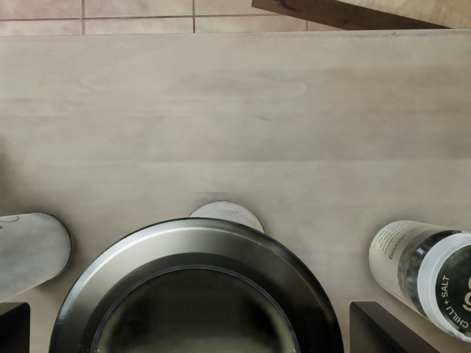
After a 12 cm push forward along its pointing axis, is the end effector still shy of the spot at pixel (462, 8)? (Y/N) Y.
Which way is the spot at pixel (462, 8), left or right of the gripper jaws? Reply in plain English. I'd say right.
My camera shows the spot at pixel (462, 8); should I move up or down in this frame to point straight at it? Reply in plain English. Shift up.
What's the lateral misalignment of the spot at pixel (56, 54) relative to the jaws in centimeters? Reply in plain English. Around 12.0 cm left.
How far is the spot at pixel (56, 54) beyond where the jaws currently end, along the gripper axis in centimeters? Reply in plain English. The spot at pixel (56, 54): 15.7 cm.
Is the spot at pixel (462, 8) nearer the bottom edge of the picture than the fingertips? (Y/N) N.
